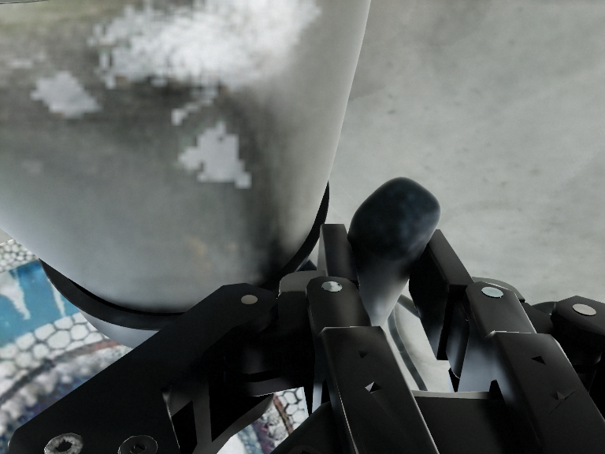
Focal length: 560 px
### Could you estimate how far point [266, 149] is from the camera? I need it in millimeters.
About 144 mm.

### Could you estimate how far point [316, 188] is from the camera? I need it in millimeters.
About 197 mm.

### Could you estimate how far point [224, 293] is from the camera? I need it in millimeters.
About 118 mm.

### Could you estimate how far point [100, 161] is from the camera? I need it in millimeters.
About 123 mm.

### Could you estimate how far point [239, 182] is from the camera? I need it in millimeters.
About 149 mm.

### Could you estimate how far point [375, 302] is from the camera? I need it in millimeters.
About 167 mm.

